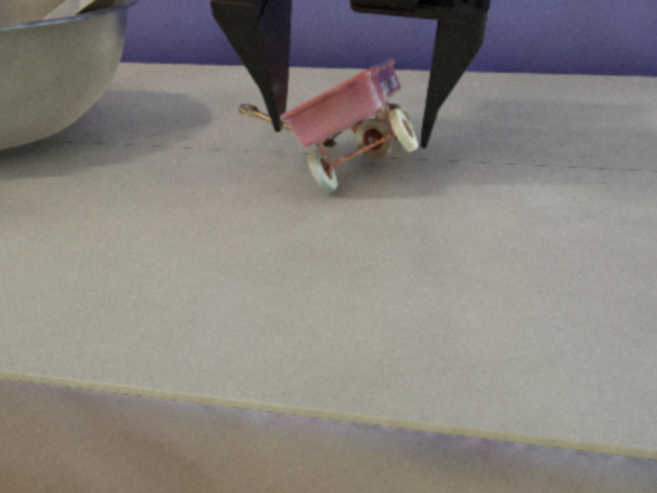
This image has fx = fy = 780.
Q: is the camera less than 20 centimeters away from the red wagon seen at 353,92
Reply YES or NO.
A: NO
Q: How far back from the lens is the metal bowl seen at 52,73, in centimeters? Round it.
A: about 42 centimeters
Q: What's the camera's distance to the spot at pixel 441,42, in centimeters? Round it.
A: about 34 centimeters
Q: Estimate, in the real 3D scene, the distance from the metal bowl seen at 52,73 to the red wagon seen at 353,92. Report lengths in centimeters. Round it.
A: about 18 centimeters
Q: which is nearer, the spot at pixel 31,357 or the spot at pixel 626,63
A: the spot at pixel 31,357
